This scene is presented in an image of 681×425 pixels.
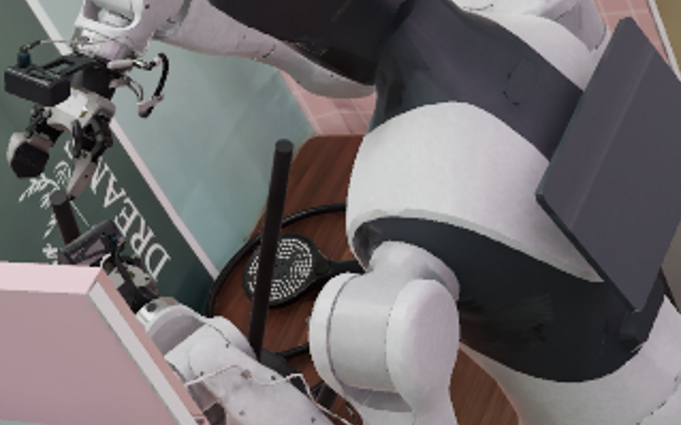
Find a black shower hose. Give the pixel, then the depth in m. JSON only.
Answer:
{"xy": [208, 312], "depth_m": 2.671}

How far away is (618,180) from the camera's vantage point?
5.746 ft

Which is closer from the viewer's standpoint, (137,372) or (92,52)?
(137,372)

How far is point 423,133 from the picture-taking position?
1737 millimetres

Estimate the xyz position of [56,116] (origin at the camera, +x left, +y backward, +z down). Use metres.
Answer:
(0.317, -1.975, -0.107)

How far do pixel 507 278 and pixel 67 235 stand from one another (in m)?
0.554

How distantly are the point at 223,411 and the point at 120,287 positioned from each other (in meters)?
0.181

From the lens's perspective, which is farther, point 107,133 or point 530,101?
point 107,133

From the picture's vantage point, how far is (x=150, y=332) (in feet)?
6.428

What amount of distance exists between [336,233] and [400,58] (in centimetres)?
98.7

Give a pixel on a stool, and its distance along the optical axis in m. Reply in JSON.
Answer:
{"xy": [276, 195], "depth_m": 2.112}

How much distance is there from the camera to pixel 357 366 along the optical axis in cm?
170.5

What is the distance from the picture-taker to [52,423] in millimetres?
1696

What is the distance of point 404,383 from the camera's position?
66.40 inches

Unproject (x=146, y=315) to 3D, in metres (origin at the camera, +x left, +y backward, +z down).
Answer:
(0.217, -1.972, 0.114)

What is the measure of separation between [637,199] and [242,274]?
1022 millimetres

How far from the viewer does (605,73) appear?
5.824 ft

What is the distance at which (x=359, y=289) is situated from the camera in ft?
5.646

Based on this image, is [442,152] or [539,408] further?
[539,408]
